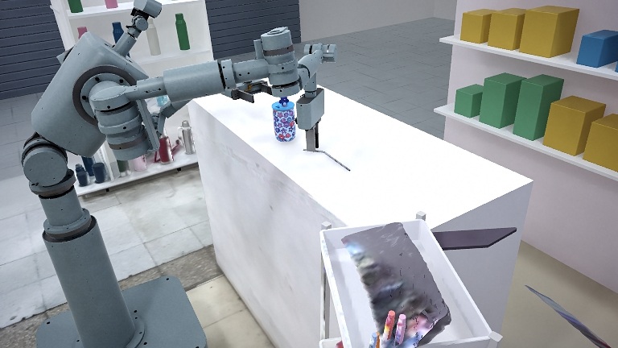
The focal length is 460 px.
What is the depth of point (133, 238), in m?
2.872
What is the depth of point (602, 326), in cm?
208.3
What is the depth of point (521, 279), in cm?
237.5
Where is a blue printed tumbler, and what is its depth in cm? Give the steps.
Position in the image: (282, 133)
Edge pixels: (283, 110), (285, 141)
Span in the image = √((285 − 283)² + (141 − 110)²) = 31 px
Actual span ≈ 11.2 cm
Distance = focal length × actual span ÷ span in the image = 460 × 11.2 ÷ 31 = 166.2 cm
